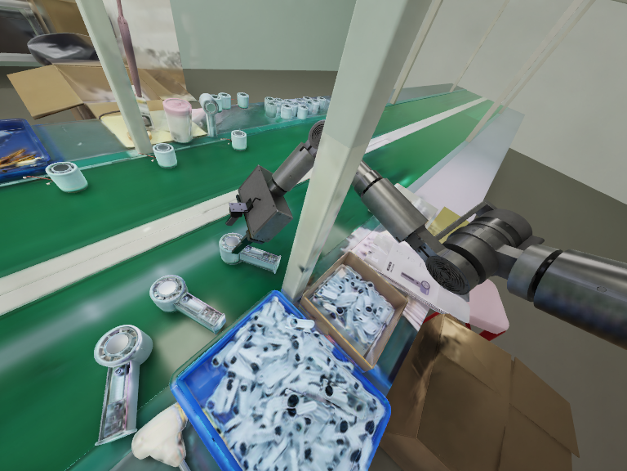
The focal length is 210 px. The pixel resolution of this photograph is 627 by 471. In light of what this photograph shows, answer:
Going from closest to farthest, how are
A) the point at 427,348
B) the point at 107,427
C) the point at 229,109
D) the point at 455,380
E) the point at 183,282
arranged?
the point at 107,427, the point at 183,282, the point at 455,380, the point at 427,348, the point at 229,109

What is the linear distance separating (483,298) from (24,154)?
1.826 metres

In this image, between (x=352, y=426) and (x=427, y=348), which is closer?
(x=352, y=426)

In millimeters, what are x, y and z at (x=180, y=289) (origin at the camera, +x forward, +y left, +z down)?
(430, 272, 110)

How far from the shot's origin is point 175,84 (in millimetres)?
1246

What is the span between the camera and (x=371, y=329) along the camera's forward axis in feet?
1.573

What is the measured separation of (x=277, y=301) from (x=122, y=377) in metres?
0.272

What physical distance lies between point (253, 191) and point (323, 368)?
38.1 cm

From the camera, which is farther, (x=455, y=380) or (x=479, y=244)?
(x=455, y=380)

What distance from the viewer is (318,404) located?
0.356 m

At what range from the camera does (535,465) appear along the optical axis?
597 millimetres

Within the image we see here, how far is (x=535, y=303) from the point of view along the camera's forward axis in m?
0.257

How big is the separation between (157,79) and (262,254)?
139.2 cm

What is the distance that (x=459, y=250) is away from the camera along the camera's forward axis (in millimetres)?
319

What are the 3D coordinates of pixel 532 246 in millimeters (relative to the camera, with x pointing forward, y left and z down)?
(269, -280, 14)

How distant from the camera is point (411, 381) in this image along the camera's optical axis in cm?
77.2

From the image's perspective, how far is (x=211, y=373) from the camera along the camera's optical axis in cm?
37.2

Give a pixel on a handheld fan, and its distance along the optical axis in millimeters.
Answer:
(226, 253), 507 millimeters
